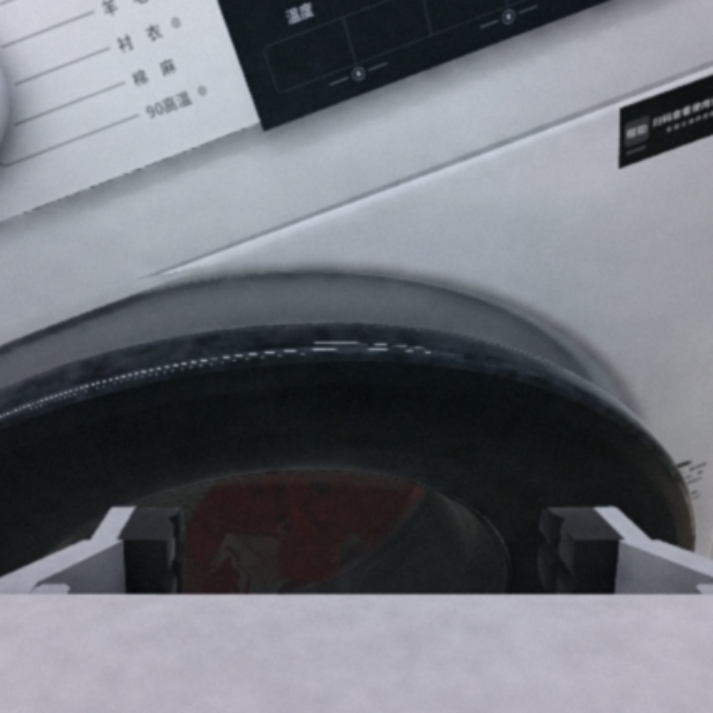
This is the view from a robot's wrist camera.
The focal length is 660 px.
Can you measure the surface at column 23, row 468 to the surface at column 464, row 92?
A) 112 millimeters B) 365 millimeters C) 62 millimeters D) 202 millimeters
D
So how far is the surface at column 69, row 122 from the surface at column 268, row 622?
A) 178 millimeters B) 91 millimeters C) 350 millimeters D) 46 millimeters
A
I want to know how far the surface at column 69, row 122 is from the camera.
A) 126 millimeters B) 200 millimeters
B
What's the depth of the surface at column 464, row 92 in this frame?
A) 455 millimeters B) 1787 millimeters C) 229 millimeters D) 901 millimeters
C
